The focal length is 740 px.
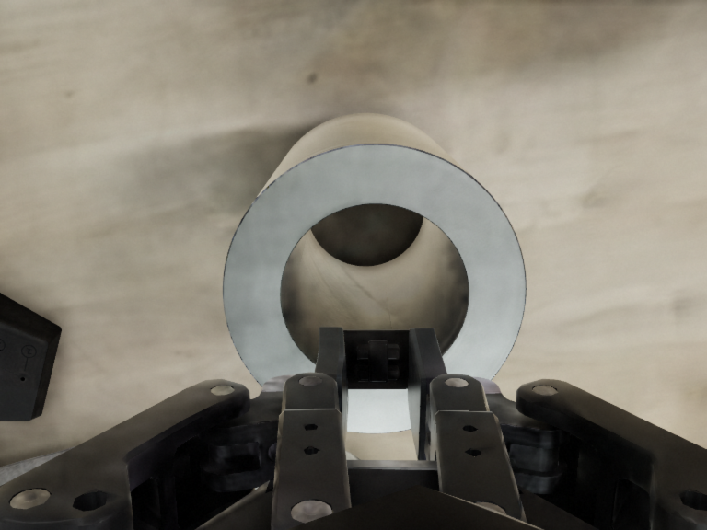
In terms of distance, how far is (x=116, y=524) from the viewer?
115 millimetres

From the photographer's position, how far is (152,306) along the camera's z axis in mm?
409

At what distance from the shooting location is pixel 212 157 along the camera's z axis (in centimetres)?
38.8

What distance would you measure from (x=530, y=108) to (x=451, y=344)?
0.18m

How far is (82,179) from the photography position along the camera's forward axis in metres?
0.39

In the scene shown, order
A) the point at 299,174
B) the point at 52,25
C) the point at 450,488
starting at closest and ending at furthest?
the point at 450,488 → the point at 299,174 → the point at 52,25

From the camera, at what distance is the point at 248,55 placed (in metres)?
0.38

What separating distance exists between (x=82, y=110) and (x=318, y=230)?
136 millimetres

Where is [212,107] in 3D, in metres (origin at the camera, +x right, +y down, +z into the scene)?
(-0.073, -0.081, 0.381)

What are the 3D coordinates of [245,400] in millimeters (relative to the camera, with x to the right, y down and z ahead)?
(-23, 28, 156)

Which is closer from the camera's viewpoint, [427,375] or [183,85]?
[427,375]

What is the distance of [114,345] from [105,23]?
0.17m

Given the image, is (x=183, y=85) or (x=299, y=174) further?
(x=183, y=85)

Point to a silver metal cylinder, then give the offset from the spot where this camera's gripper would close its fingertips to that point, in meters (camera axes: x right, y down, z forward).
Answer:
[468,253], offset (0.031, -0.032, 0.033)

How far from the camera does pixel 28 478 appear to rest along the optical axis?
0.12m

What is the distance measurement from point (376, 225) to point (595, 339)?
0.14 metres

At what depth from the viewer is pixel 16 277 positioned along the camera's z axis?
15.94 inches

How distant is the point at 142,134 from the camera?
38.5 centimetres
